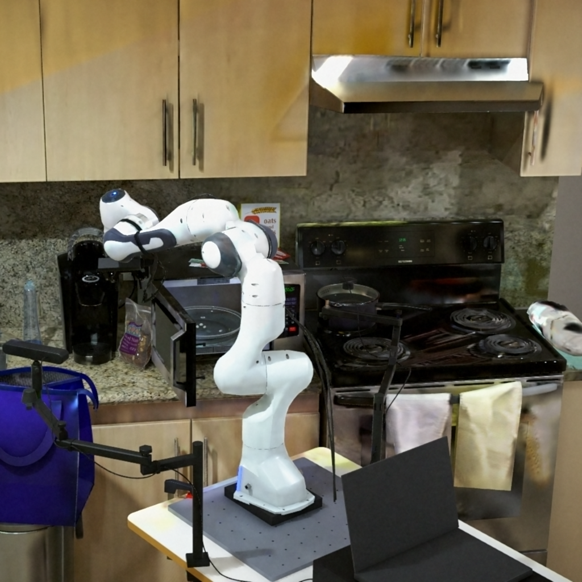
**Question:** How far do you reckon the cabinet door at x=248, y=67 is from the yellow towel at x=483, y=415, in m?
**Answer:** About 1.27 metres

**Question:** How far from the camera would you say pixel x=331, y=7 is, in m?
**Answer:** About 3.88 metres

**Question:** Under 3 metres from the camera, the snack mix bag at x=138, y=339?
**Answer:** No

**Question:** Determine whether the cabinet door at x=248, y=67 is positioned at a distance of less than 8 metres from the camera.
**Answer:** Yes

**Question:** What distance is pixel x=136, y=203 from the camera at, in m?
**Answer:** About 3.57 metres

**Question:** What depth would a depth sensor at the camera report for the yellow towel at x=483, y=415, in m?
**Answer:** About 3.93 metres

**Question:** Distance of pixel x=538, y=19 from the lens, in m?
**Answer:** About 3.97 metres

